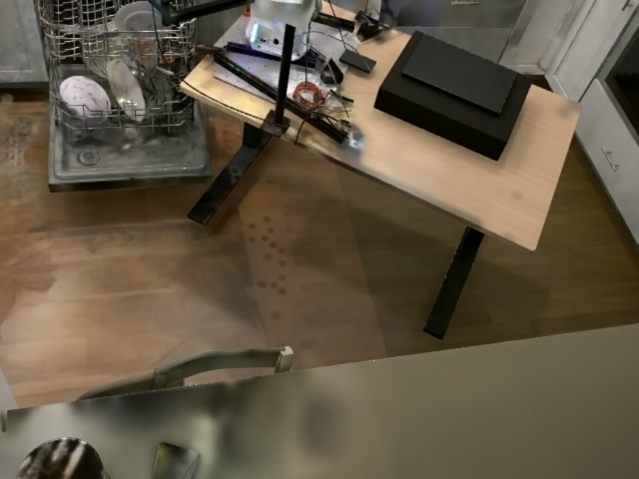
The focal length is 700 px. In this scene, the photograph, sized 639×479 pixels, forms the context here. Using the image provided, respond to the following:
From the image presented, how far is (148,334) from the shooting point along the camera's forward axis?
2.507 m

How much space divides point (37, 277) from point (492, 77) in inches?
69.23

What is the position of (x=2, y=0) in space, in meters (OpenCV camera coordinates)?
(-1.192, -0.900, 2.648)

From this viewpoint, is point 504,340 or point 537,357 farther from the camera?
point 504,340

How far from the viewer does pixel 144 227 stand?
277.5cm

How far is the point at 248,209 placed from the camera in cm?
290.9

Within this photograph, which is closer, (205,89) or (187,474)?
(187,474)

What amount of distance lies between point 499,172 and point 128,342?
4.575ft

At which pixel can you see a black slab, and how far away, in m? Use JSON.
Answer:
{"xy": [450, 74], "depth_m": 2.314}

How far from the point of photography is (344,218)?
9.719 feet

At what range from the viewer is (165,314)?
2564 mm

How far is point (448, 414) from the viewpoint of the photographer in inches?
59.41

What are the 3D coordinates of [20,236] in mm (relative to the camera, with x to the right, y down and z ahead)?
(-1131, -13, 2662)

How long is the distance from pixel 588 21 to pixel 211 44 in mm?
1711

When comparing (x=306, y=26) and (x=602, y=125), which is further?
(x=602, y=125)

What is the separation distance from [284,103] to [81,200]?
3.654ft

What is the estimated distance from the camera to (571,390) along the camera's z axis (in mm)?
1591

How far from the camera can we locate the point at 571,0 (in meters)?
3.202
